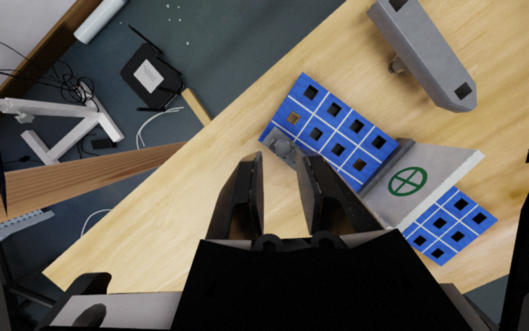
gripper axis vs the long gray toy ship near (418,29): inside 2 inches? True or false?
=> False
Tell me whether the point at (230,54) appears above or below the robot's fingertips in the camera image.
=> Above
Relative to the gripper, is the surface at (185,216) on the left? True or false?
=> True
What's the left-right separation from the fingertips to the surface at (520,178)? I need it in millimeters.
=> right: 209
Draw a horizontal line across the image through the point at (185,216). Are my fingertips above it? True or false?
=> True
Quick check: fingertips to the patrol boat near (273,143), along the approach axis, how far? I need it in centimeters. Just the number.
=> 1.0
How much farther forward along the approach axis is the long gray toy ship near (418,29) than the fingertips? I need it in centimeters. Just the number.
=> 2.9
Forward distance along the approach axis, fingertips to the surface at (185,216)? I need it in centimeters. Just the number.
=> 1.0
